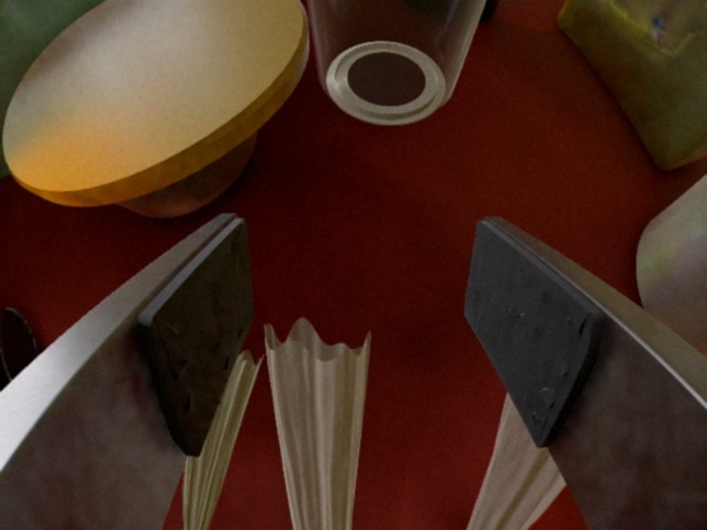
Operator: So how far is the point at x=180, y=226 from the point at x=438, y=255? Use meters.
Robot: Approx. 0.113 meters.
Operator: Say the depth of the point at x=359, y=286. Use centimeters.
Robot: Approx. 14.2 centimeters.
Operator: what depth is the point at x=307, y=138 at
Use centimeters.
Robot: Approx. 16.0 centimeters.
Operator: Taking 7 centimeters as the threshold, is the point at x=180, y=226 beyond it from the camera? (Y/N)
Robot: Y.
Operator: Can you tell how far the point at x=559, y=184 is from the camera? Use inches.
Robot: Approx. 6.0 inches.
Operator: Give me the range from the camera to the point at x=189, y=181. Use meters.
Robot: Approx. 0.122 meters.
